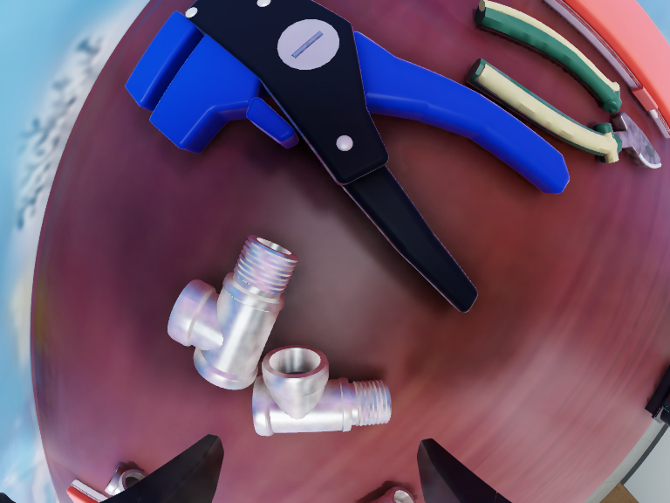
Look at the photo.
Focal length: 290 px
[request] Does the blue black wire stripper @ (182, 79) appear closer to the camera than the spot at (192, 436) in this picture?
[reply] Yep.
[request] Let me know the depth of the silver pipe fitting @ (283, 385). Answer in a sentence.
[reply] The silver pipe fitting @ (283, 385) appears at a camera distance of 9.0 cm.
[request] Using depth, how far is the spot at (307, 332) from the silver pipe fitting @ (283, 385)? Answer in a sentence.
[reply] As the crow flies, the spot at (307, 332) to the silver pipe fitting @ (283, 385) is 2.8 cm.
